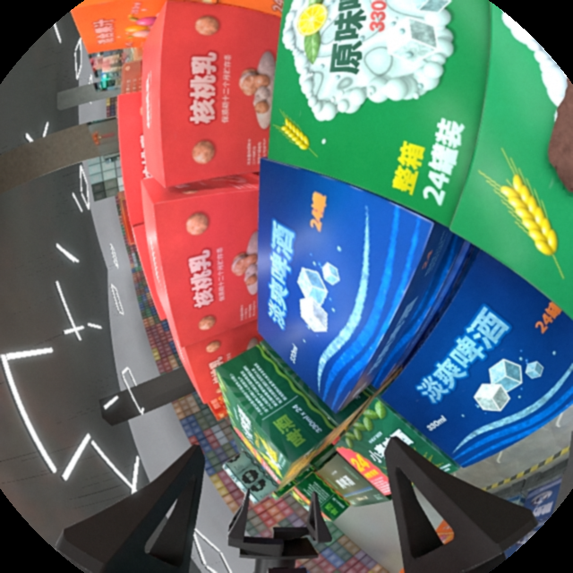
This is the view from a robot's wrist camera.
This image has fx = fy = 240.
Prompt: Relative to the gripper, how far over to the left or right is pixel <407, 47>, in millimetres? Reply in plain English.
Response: I need to move sideways to line up with pixel <407, 47>, and the move is 102 millimetres right.

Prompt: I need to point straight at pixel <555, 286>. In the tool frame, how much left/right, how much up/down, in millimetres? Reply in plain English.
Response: In the gripper's own frame, pointing the fingers straight at pixel <555, 286> calls for a shift of 187 millimetres right and 74 millimetres up.

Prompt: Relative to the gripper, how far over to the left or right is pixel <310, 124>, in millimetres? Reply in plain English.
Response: I need to move sideways to line up with pixel <310, 124>, and the move is 24 millimetres right.

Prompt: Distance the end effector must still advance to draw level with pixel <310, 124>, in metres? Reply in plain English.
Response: In the pointing direction, the distance still to close between the jaws and pixel <310, 124> is 0.222 metres.

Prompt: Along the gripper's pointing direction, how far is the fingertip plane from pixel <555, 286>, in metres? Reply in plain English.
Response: Counting only the direction the gripper points, pixel <555, 286> is ahead of the jaw tips by 0.025 metres.

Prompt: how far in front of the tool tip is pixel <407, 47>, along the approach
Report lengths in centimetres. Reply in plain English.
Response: Moving straight along its axis, the tool tip reaches the level of pixel <407, 47> after 10.7 centimetres.

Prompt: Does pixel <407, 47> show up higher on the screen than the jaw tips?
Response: Yes.

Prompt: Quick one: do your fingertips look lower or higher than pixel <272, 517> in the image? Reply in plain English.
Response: In the image, the fingertips appear higher than pixel <272, 517>.

